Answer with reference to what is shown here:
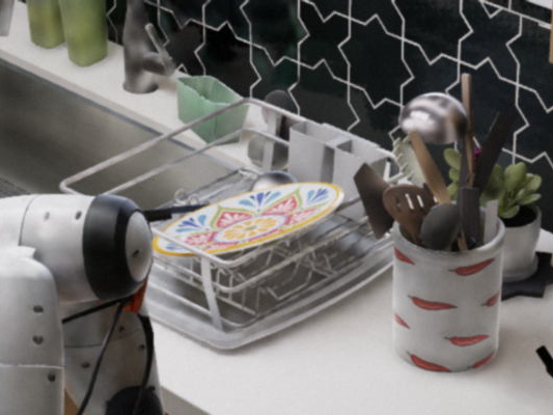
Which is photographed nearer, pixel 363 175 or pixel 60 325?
pixel 60 325

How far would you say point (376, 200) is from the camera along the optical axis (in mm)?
2600

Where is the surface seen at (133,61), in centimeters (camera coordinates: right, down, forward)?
(-22.7, -23.1, 331.5)

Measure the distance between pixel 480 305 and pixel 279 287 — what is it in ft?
1.06

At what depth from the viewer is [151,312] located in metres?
2.71

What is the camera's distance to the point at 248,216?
2.81 meters

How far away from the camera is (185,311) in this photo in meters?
2.73

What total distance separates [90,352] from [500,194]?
0.77 metres

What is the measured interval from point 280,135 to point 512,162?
14.47 inches

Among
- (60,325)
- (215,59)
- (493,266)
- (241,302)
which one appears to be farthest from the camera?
(215,59)

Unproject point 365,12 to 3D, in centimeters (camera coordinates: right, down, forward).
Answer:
(13.0, -28.3, 304.2)

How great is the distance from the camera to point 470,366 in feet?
8.54

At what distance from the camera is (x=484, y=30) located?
2.88m

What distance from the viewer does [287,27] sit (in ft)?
10.43

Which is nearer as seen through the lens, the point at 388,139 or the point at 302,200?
the point at 302,200

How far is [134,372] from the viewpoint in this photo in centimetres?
217.1

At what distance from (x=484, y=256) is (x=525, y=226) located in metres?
0.23
